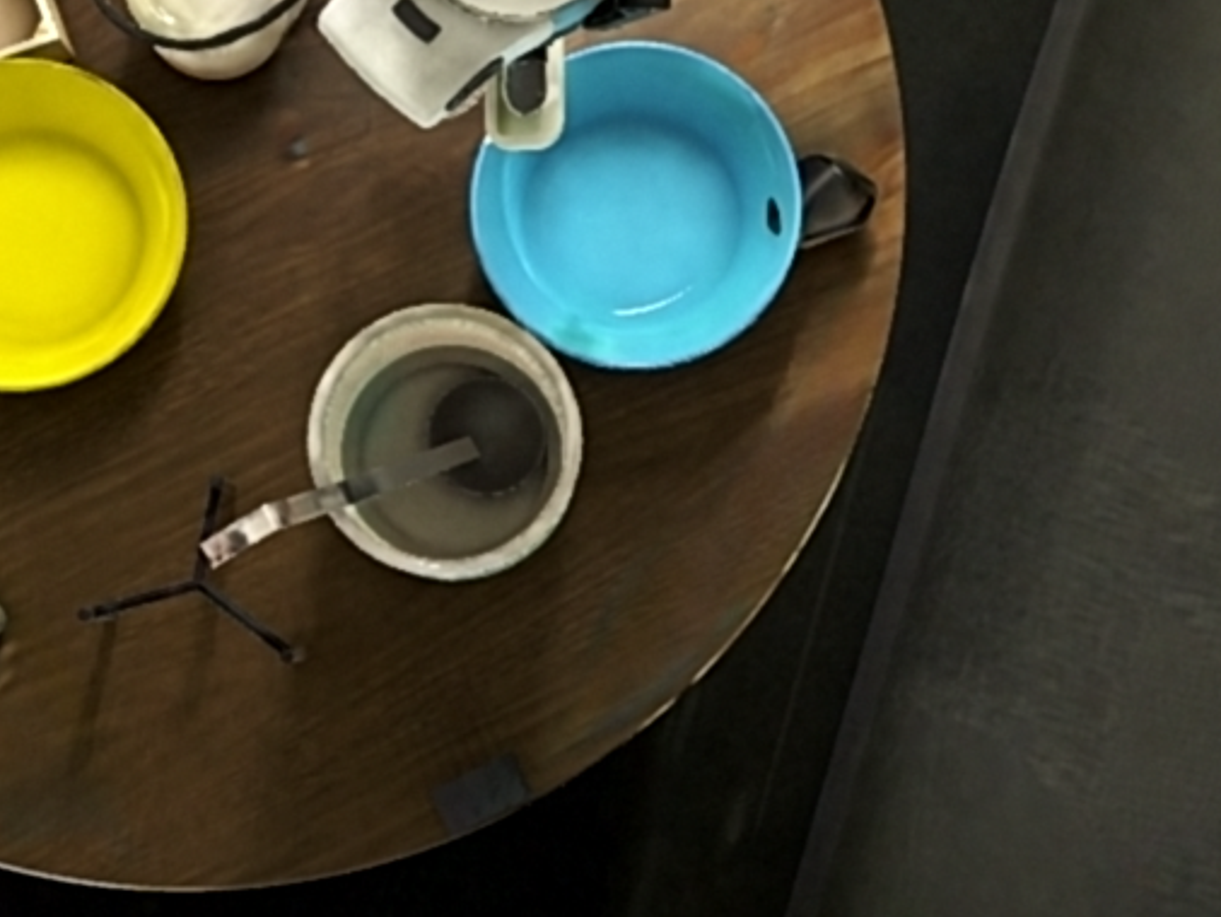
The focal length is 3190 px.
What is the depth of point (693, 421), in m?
1.741
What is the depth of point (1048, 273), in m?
2.482
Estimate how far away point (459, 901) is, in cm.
269.8
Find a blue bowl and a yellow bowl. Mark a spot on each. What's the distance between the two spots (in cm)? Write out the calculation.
Blue bowl: at (638, 261), depth ≈ 174.7 cm
Yellow bowl: at (68, 242), depth ≈ 173.1 cm
Offset in the image plane ≈ 30.9 cm
Depth offset = 174.7 - 173.1 = 1.6 cm
Total distance = √(offset in the image plane² + depth offset²) = √(30.9² + 1.6²) = 30.9 cm
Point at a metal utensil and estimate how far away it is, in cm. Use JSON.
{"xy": [469, 430], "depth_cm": 172.3}
